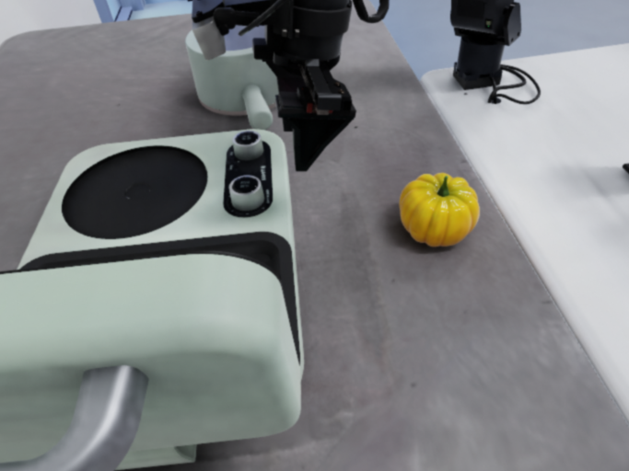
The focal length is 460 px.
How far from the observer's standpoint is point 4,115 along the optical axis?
2.428 feet

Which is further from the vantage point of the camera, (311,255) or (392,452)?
(311,255)

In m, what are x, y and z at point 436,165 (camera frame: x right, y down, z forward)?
(0.155, -0.090, 0.588)

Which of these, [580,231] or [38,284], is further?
[580,231]

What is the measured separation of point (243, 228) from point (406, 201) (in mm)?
169

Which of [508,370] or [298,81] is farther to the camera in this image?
[298,81]

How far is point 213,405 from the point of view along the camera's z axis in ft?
0.678

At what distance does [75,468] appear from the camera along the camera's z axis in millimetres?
138

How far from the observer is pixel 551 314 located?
1.400 ft

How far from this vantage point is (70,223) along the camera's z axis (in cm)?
47.5

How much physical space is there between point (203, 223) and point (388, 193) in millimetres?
225

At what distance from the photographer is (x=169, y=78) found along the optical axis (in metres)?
0.796

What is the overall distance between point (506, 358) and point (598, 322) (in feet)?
0.310

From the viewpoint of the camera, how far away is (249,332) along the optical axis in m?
0.157

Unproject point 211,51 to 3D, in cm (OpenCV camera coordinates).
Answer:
(-7.5, -13.4, 33.3)

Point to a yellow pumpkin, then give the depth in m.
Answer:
(426,201), 0.462 m

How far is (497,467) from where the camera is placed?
33.9 cm

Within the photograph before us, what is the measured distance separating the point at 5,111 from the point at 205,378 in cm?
78.1
